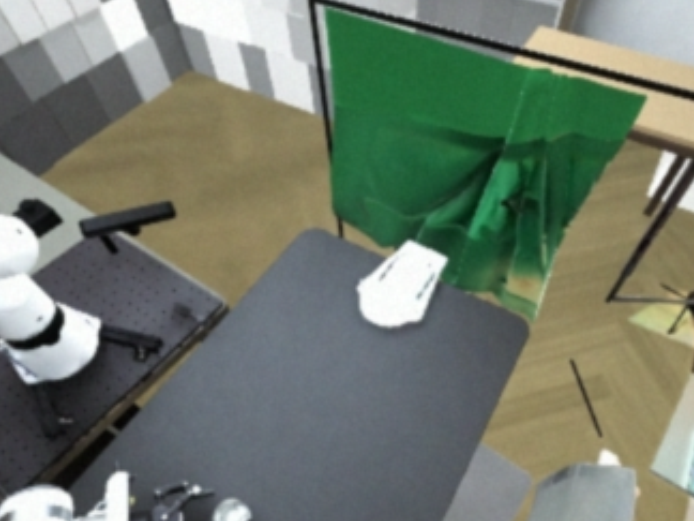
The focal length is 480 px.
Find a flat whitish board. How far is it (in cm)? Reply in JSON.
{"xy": [382, 290], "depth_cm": 122.5}
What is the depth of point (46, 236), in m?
1.339
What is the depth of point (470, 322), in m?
1.200
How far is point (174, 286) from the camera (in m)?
1.234
